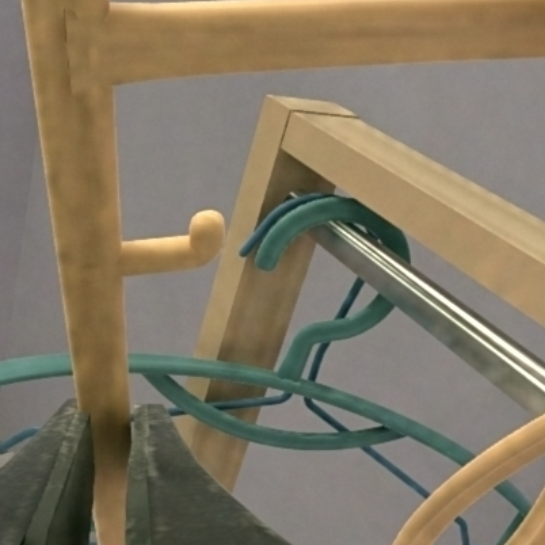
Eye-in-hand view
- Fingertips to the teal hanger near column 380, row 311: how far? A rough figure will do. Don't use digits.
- Twenty centimetres
